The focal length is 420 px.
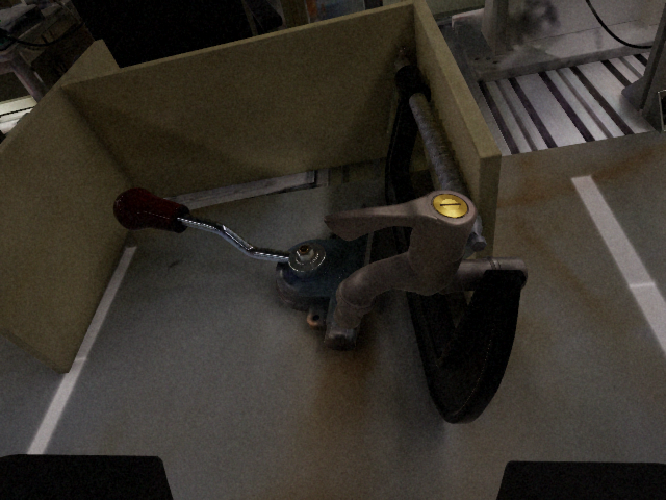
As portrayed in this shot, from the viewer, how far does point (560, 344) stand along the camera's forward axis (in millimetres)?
322

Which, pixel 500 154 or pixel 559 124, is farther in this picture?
pixel 559 124

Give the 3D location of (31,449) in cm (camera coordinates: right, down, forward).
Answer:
(-25.6, 16.9, 35.8)

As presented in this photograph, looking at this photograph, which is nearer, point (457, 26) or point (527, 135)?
point (527, 135)

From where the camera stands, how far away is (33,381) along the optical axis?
40.6 centimetres

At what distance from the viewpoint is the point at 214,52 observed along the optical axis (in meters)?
0.43

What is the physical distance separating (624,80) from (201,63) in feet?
1.72

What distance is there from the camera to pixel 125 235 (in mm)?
524

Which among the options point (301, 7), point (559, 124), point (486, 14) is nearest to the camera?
point (559, 124)

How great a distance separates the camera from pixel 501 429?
29.0cm

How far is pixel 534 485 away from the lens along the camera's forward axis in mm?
43

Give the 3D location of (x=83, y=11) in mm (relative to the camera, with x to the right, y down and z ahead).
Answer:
(-771, -736, 1303)

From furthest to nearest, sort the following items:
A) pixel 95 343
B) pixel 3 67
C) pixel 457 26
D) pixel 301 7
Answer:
pixel 3 67 > pixel 457 26 > pixel 301 7 > pixel 95 343

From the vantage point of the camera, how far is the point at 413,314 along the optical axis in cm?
35.7

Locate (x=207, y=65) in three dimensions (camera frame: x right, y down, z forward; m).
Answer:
(-0.130, -0.192, 0.438)

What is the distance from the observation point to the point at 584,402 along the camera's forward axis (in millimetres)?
291

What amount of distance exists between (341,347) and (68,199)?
0.33 m

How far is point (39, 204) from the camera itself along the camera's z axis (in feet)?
1.31

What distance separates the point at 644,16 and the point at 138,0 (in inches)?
53.65

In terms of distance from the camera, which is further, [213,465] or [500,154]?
[213,465]

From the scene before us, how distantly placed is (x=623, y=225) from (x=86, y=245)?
0.54 metres

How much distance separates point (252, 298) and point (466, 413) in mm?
237

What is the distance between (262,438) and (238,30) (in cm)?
149.3
